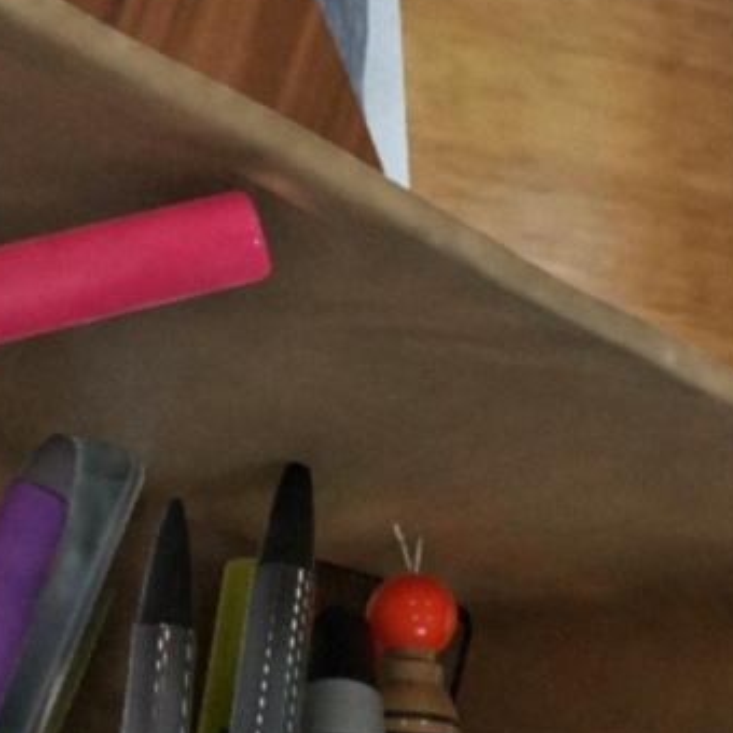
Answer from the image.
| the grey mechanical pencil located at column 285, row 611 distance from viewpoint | 0.191 m. |
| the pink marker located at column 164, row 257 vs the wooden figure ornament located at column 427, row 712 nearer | The pink marker. |
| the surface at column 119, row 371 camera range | 0.193 m. |
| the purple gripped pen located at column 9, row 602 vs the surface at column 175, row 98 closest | The surface at column 175, row 98. |
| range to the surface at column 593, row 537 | 0.199 m. |
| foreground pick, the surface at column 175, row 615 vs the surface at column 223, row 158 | The surface at column 223, row 158. |
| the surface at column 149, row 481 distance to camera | 0.218 m. |
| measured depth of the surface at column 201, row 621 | 0.228 m. |
